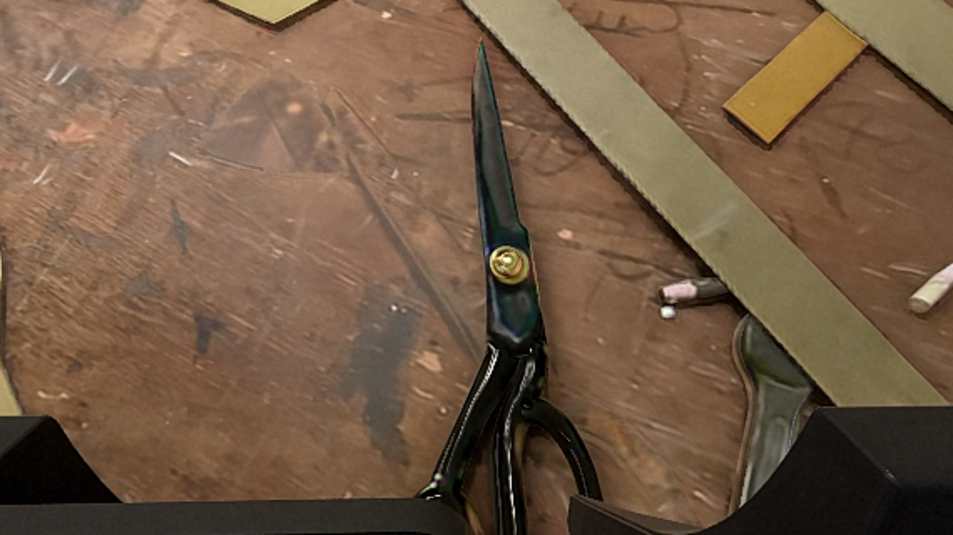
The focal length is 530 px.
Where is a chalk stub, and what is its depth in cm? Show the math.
Pixel: (693, 293)
Opposite edges: (658, 295), (722, 284)
Span in the image = sqrt((722 - 658)^2 + (295 - 284)^2) = 65 px
Physical span ≈ 2.8 cm
Depth = focal length * physical span / span in the image = 530 * 2.8 / 65 = 22.8 cm
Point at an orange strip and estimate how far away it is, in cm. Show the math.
Pixel: (779, 97)
Opposite edges: (775, 57), (815, 96)
Span in the image = sqrt((815 - 775)^2 + (96 - 57)^2) = 56 px
Physical span ≈ 2.9 cm
Depth = focal length * physical span / span in the image = 530 * 2.9 / 56 = 27.4 cm
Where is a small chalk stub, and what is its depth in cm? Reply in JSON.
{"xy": [932, 288], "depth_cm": 23.2}
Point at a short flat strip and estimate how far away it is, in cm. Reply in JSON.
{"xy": [796, 325], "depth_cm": 22.1}
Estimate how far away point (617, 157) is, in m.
0.243
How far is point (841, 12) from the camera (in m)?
0.279
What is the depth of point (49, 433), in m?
0.050
